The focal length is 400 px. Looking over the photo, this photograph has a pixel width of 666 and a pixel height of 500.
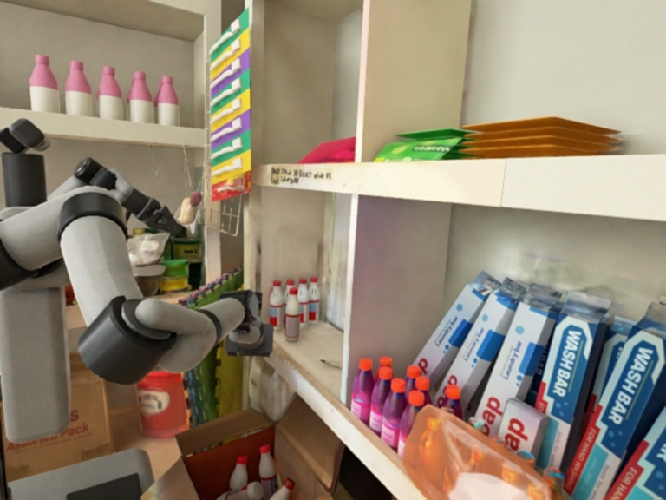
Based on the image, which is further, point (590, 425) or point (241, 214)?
point (241, 214)

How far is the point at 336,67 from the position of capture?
1.205m

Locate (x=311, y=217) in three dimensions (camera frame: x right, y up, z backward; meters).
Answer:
(-0.065, 0.100, -1.246)

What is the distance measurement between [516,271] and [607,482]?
13.15 inches

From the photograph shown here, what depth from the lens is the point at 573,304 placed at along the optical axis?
565 mm

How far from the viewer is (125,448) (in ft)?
4.550

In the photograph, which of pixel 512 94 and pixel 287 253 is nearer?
pixel 512 94

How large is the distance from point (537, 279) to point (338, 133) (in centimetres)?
73.9

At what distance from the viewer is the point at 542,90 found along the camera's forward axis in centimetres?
67.3

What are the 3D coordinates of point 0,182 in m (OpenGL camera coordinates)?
(-1.087, 0.220, -1.322)

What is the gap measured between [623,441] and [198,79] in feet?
5.251

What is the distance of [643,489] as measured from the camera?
43.5cm

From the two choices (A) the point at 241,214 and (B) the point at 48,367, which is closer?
(B) the point at 48,367

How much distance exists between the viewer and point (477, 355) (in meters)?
0.676

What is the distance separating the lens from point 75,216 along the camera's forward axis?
554 millimetres

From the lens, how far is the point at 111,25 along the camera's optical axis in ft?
4.616

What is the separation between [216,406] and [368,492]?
49.5 cm
